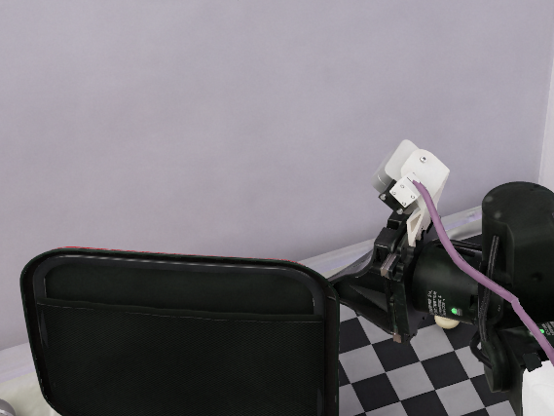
(1) What is the Euclidean distance between the spot at 292,273 and the spot at 145,49 (centimetres)? Number only.
Solution: 25
(2) Tell me how far into the scene the spot at 216,227 sits, measured from the camera. [centimetres] Number only.
Solution: 204
(3) is the spot at 145,49 further away than 300cm from cam
Answer yes or no.
Solution: No.
(4) Tell me how far into the scene the spot at 88,255 sits, measured from the camera. [centimetres] Number only.
Solution: 172
(5) Distance from the spot at 431,13 to the spot at 485,157 (centimetres)? Number only.
Solution: 24
(6) From this vantage point, how far off is the spot at 292,273 (centimetres)? Number only.
Solution: 172
